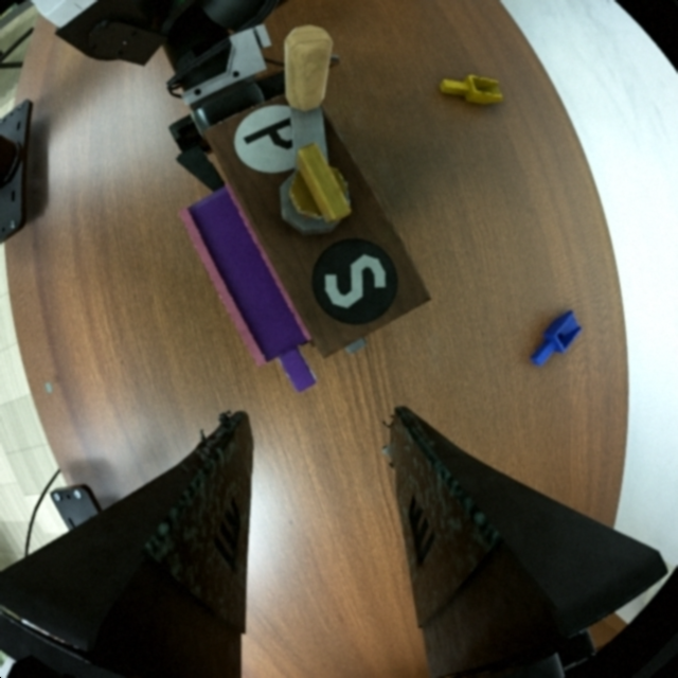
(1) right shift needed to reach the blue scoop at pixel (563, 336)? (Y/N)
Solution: Y
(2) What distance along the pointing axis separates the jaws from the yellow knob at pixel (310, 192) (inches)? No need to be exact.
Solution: About 2 inches
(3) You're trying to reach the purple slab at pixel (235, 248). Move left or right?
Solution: Left
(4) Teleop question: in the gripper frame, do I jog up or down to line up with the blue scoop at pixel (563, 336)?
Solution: Down
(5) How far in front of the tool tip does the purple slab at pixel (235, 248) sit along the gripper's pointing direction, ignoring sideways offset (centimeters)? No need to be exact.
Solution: About 13 centimeters
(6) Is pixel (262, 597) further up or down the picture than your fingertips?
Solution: Down
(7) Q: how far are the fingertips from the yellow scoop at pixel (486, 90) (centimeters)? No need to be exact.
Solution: About 44 centimeters
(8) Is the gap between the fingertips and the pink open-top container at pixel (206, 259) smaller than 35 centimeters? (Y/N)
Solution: Y
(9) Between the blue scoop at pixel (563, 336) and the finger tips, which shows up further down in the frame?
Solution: The finger tips
